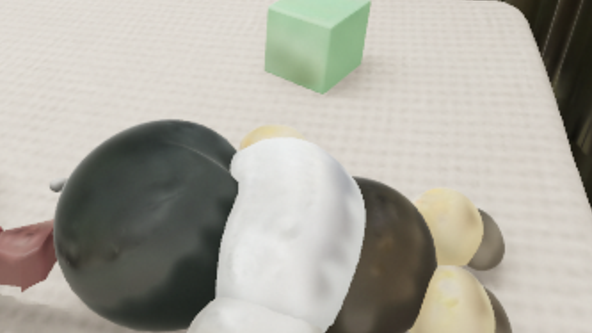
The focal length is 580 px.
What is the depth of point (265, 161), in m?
0.226
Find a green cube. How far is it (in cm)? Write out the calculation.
Position in the image: (301, 32)
Edges: (266, 24), (362, 51)
Apparent size = sqrt((362 - 266)^2 + (51 - 24)^2) = 100 px
True size: about 7.1 cm
Distance = focal length * true size / apparent size = 580 * 7.1 / 100 = 41.2 cm
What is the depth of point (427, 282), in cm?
22.6
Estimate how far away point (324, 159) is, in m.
0.235
